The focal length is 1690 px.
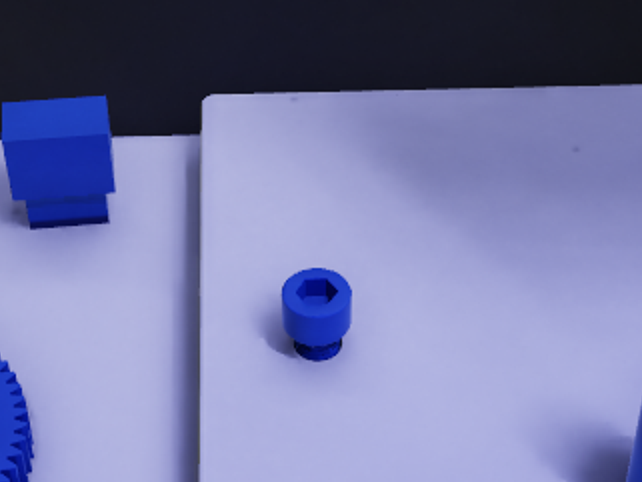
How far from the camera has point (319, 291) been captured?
1.042 ft

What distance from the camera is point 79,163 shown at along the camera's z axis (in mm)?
352

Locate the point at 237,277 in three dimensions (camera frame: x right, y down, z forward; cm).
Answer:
(-1.6, 0.7, 33.5)

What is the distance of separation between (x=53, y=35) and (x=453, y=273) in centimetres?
13.8

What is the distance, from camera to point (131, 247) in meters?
0.362

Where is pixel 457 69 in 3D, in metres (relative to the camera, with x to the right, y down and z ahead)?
(0.033, -0.042, 0.413)

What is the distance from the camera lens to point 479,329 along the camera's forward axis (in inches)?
12.79

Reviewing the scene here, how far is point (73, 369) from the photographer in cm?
33.8

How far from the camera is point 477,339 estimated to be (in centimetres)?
32.3

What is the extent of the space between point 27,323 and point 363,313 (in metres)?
0.069

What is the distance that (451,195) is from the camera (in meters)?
0.352

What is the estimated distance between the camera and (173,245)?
1.189 ft

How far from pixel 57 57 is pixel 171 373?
0.111m

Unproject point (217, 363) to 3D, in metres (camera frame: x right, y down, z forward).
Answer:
(-0.019, 0.023, 0.319)

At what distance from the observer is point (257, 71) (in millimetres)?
413
